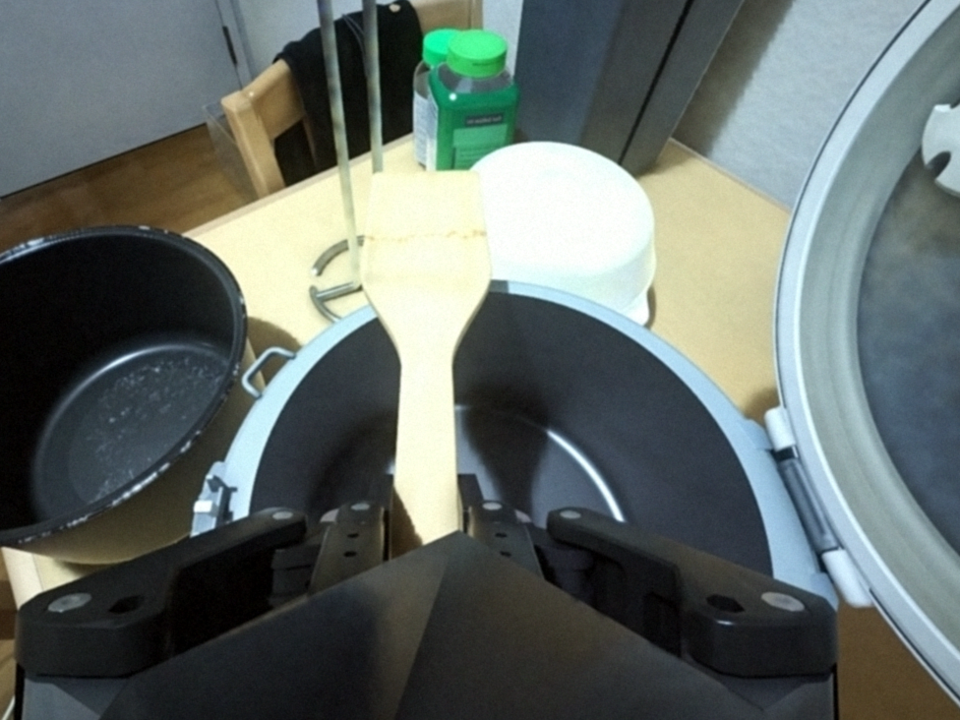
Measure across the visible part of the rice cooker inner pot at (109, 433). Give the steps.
Real span ≈ 23.1 cm
Opposite edges: (33, 553), (65, 232)
Apparent span = √((65 − 33)² + (553 − 232)²) = 323 px
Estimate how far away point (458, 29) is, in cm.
80.4
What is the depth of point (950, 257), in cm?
17.8
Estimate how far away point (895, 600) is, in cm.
17.9
